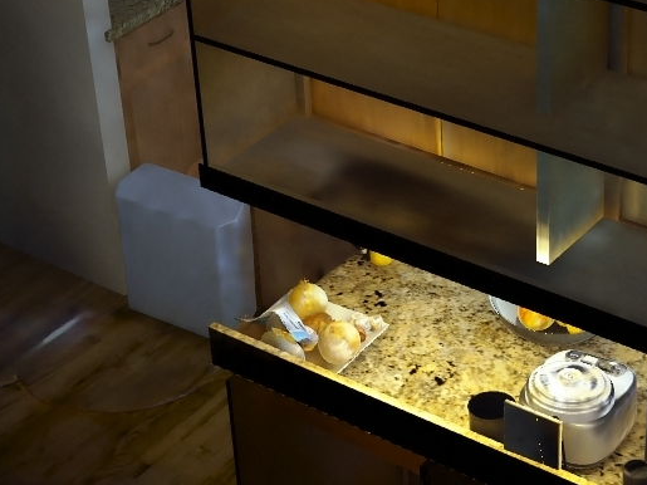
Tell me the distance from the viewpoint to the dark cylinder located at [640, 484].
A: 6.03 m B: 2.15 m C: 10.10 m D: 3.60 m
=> D
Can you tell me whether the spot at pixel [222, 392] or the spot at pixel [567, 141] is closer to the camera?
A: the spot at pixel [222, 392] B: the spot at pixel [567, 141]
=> B
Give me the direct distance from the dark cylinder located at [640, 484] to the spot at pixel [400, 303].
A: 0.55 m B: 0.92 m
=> B
